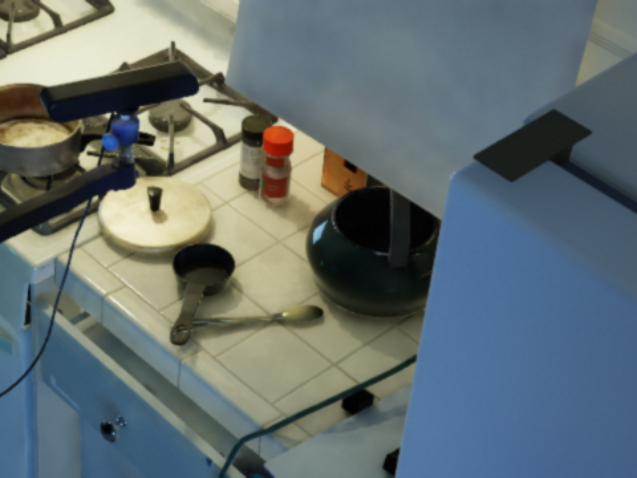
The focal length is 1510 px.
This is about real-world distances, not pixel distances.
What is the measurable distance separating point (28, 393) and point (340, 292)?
20.96 inches

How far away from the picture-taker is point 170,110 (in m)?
2.365

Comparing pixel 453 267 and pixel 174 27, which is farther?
pixel 174 27

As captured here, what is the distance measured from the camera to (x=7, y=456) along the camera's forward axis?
7.717 feet

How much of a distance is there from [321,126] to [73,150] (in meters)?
0.436

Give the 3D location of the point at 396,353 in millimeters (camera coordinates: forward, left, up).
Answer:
(1980, -102, -150)

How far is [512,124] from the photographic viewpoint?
5.541 feet

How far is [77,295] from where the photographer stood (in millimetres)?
2062

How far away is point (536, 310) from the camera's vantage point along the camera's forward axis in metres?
1.072

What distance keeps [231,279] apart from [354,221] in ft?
0.672

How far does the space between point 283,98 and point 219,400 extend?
15.56 inches

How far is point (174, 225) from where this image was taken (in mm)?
2106

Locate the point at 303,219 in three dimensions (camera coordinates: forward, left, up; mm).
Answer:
(2171, 22, 28)

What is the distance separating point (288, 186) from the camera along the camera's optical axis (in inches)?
85.73

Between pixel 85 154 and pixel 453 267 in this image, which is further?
pixel 85 154

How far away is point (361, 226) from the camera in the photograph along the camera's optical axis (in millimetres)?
2150

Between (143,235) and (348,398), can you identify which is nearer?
(348,398)
